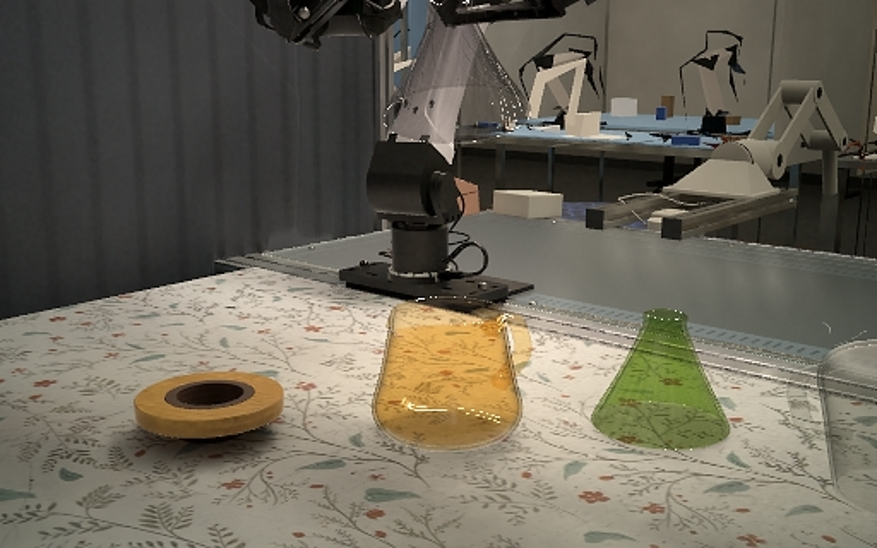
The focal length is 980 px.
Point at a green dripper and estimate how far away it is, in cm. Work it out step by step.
Location: (651, 374)
Endpoints: (623, 363), (726, 415)
Size in the image = sqrt((726 - 623)^2 + (415 - 363)^2) = 115 px
Actual size: about 7.9 cm
Depth = focal length * actual size / size in the image = 980 * 7.9 / 115 = 67.3 cm
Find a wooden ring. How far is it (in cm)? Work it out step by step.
Location: (199, 396)
Endpoints: (133, 407), (283, 407)
Size in the image = 283 - 133 = 150 px
Actual size: about 9.8 cm
Depth = focal length * actual size / size in the image = 980 * 9.8 / 150 = 64.0 cm
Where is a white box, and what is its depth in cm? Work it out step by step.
Location: (507, 199)
Endpoints: (493, 204), (561, 204)
Size in the image = 561 - 493 = 68 px
Actual size: about 11.0 cm
Depth = focal length * actual size / size in the image = 980 * 11.0 / 68 = 158.5 cm
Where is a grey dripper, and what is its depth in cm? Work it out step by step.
Location: (453, 69)
Endpoints: (410, 63), (530, 115)
Size in the image = sqrt((530 - 410)^2 + (115 - 63)^2) = 131 px
Actual size: about 9.4 cm
Depth = focal length * actual size / size in the image = 980 * 9.4 / 131 = 70.3 cm
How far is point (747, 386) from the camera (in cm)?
77.1
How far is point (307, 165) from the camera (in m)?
1.345
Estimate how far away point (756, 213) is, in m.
1.554
